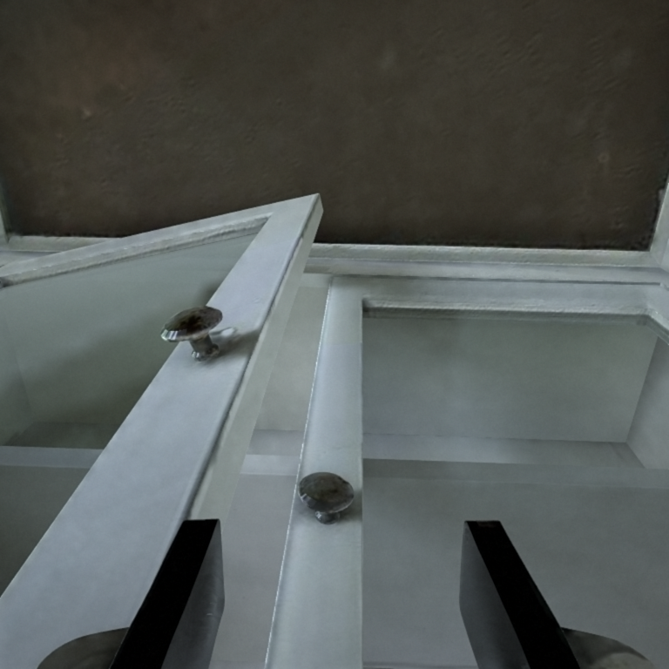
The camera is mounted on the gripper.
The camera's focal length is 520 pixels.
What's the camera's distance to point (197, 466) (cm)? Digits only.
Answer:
19.8
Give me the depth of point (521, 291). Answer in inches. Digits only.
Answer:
28.6
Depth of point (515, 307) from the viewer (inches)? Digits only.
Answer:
26.8
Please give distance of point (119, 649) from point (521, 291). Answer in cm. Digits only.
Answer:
72.3
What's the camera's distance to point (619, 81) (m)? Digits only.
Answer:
0.727
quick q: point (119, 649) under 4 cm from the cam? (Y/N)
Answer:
N
